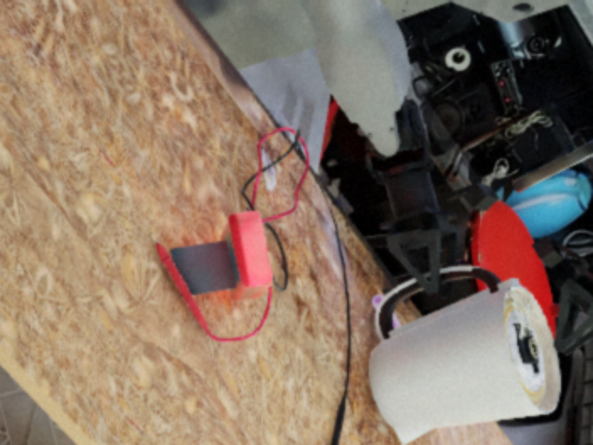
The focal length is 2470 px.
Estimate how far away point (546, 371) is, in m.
3.12
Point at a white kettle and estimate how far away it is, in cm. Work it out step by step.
Position in the image: (470, 354)
Edges: (369, 368), (550, 329)
Span in pixels = sqrt((550 - 369)^2 + (368 - 329)^2) = 185 px
Physical span ≈ 23.7 cm
Distance from the camera = focal length * physical span / span in pixels = 2470 * 23.7 / 185 = 316.4 cm
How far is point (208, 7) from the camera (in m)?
3.34
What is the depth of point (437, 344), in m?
3.03
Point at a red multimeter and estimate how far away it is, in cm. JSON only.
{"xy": [245, 273], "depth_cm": 266.4}
